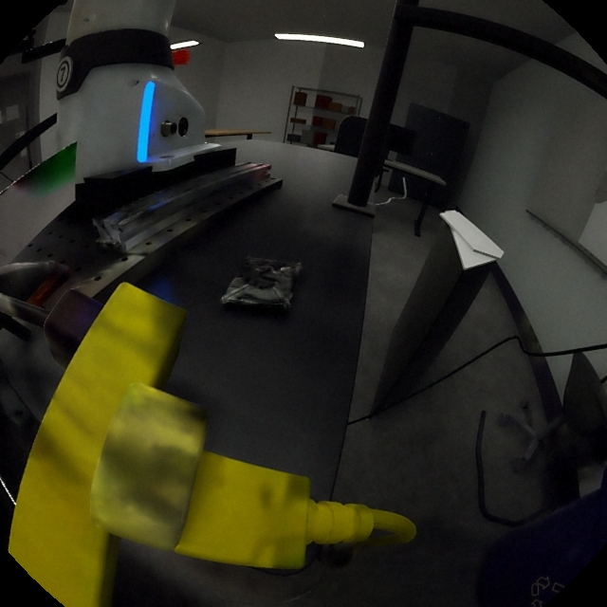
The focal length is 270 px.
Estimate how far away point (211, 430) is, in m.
0.092
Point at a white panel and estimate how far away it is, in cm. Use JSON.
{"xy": [462, 225], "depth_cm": 86.1}
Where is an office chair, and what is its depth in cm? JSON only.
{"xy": [582, 416], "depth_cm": 51.7}
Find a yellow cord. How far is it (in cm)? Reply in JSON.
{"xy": [398, 521], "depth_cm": 8.4}
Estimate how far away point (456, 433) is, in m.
0.978
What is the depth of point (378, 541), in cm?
15.8
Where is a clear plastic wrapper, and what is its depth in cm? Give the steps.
Pixel: (253, 285)
Endpoints: (233, 279), (294, 288)
Size in pixels = √((294 − 233)² + (288 − 279)²) = 62 px
Physical size ≈ 3.9 cm
Depth = focal length × physical size ÷ size in pixels = 270 × 3.9 ÷ 62 = 17.0 cm
